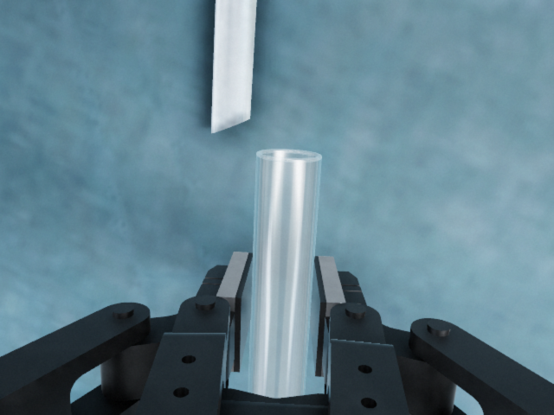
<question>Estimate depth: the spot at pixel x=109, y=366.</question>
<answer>approx. 0.103 meters</answer>
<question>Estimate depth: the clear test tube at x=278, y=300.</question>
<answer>approx. 0.142 meters</answer>
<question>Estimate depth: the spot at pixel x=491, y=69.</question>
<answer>approx. 0.157 meters</answer>
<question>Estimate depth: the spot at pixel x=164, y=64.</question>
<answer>approx. 0.160 meters</answer>
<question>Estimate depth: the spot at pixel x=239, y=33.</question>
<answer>approx. 0.143 meters</answer>
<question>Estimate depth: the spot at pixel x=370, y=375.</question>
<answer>approx. 0.079 meters</answer>
